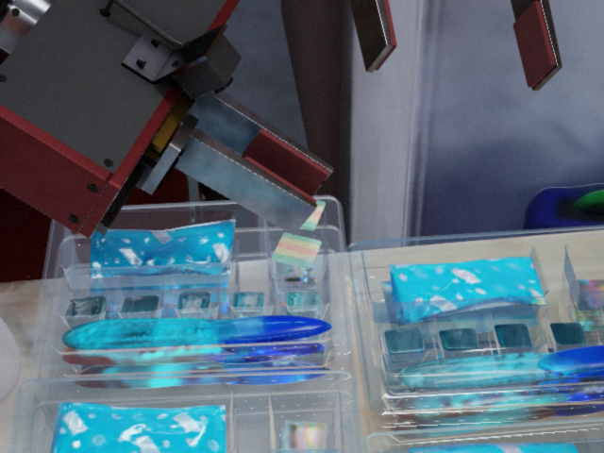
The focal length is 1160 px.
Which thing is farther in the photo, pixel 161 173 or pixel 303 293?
pixel 303 293

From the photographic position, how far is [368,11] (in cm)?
59.2

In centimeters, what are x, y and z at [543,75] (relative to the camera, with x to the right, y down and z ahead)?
(12.9, -8.1, 62.4)

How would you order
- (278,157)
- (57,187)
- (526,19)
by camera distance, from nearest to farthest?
1. (57,187)
2. (278,157)
3. (526,19)

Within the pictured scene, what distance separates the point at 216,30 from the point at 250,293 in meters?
0.134

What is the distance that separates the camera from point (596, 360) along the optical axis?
54.4 centimetres

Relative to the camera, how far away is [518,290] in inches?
23.03

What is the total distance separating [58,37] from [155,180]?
8.0 centimetres

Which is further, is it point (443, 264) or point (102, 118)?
point (443, 264)

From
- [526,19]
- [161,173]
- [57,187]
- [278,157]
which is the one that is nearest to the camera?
[57,187]

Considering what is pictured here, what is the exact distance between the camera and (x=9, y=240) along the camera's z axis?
126.7cm

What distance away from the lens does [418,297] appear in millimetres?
586

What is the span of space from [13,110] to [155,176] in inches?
3.14

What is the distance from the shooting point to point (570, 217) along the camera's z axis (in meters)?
1.026

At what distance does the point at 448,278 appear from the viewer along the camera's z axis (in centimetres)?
59.4

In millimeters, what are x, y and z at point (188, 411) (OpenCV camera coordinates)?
(-53, 85, 538)

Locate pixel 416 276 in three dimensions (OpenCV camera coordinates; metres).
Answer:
(0.059, 0.025, 0.598)

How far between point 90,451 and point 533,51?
1.036 feet

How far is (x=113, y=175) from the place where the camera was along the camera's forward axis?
510 millimetres

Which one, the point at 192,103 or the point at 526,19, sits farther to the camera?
the point at 526,19

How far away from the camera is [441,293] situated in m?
0.586

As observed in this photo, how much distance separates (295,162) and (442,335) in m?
0.113

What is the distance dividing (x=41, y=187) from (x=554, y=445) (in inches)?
10.15
